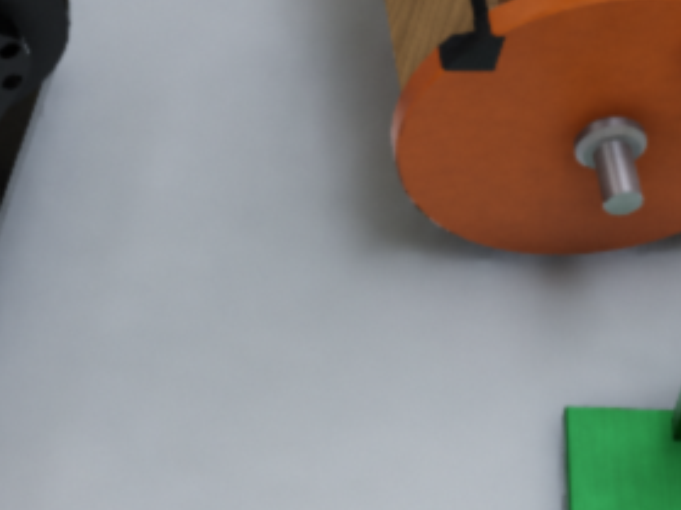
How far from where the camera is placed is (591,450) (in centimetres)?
81.9

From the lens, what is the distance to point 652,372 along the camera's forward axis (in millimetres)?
847

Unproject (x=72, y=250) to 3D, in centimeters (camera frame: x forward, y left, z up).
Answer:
(86.0, 8.4, 0.1)

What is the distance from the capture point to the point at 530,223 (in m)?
0.851

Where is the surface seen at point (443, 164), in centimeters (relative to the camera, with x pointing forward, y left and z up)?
(81.9, -3.1, 2.7)

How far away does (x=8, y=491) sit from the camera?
809 millimetres

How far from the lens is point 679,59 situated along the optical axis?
0.790 m

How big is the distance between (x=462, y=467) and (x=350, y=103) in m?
0.142

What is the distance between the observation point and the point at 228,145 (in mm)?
887

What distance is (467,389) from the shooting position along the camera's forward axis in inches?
33.03

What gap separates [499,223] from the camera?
33.42 inches

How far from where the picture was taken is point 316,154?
88.7 centimetres

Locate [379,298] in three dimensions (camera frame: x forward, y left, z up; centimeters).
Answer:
(85.6, -1.2, -1.4)
